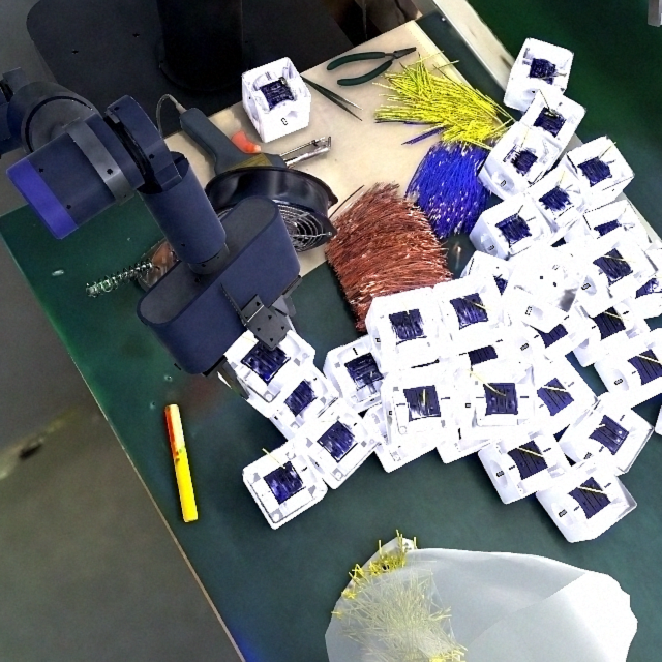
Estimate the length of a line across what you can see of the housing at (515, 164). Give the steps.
Real size: about 10.4 cm
Endpoints: (494, 194), (537, 134)
Size in the image = sqrt((537 - 494)^2 + (194 - 134)^2) = 74 px
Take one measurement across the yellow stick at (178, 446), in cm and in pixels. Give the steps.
Real size: about 14.9 cm
Endpoints: (171, 405), (191, 521)
Size in the image = sqrt((191 - 171)^2 + (521 - 405)^2) = 118 px
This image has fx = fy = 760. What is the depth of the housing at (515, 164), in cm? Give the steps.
Distance from the camera = focal length * real size / size in the image = 760 * 10.4 / 74 = 106.8 cm
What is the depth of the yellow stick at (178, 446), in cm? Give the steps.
Distance from the camera = focal length * real size / size in the image = 760 * 14.9 / 118 = 96.0 cm
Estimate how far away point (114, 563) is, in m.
1.613
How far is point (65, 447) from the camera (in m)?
1.683
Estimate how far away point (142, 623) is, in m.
1.579
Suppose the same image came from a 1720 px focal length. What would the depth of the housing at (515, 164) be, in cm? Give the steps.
Distance from the camera = focal length * real size / size in the image = 1720 * 10.4 / 74 = 241.7 cm
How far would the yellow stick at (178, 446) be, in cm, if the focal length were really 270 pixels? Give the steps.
Distance from the camera = focal length * real size / size in the image = 270 * 14.9 / 118 = 34.1 cm
